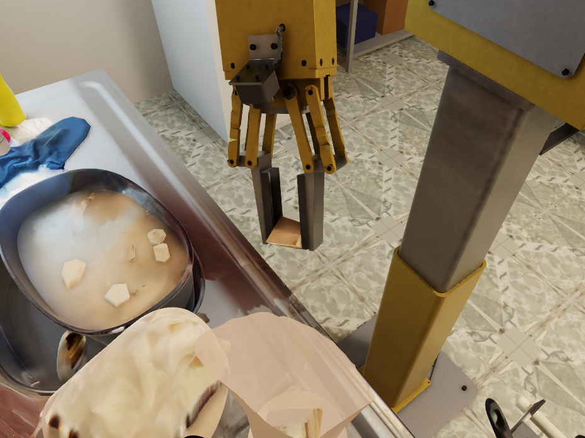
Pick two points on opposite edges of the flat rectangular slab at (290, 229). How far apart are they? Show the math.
True size ≈ 2.6 cm
Edges: (285, 247), (294, 220)
Apparent size = √((294 - 285)² + (247 - 220)²) = 28 px
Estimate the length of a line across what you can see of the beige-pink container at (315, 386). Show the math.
True size ≈ 11.8 cm
Edges: (247, 417), (356, 368)
Apparent size = √((356 - 247)² + (417 - 368)²) = 120 px
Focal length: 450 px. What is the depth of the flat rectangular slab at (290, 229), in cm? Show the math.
Depth = focal length × true size / apparent size = 450 × 2.6 / 28 = 41.8 cm
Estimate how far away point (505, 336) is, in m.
1.742
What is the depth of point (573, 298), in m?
1.861
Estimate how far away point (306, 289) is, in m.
1.847
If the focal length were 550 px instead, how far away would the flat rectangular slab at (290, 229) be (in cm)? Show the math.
Depth = focal length × true size / apparent size = 550 × 2.6 / 28 = 51.1 cm
